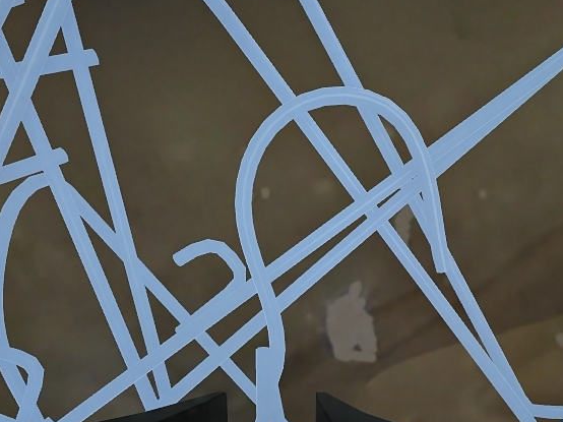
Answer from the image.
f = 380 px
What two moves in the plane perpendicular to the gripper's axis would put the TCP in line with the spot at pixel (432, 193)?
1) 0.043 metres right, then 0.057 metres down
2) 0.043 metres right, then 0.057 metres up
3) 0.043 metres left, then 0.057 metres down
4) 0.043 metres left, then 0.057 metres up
2) 0.043 metres right, then 0.057 metres up

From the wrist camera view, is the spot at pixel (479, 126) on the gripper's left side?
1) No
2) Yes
1) No

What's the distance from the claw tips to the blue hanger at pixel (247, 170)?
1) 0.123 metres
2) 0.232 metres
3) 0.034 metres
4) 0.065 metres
4) 0.065 metres

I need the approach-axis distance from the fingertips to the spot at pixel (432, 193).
0.015 metres

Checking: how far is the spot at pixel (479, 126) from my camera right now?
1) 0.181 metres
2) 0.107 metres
2) 0.107 metres

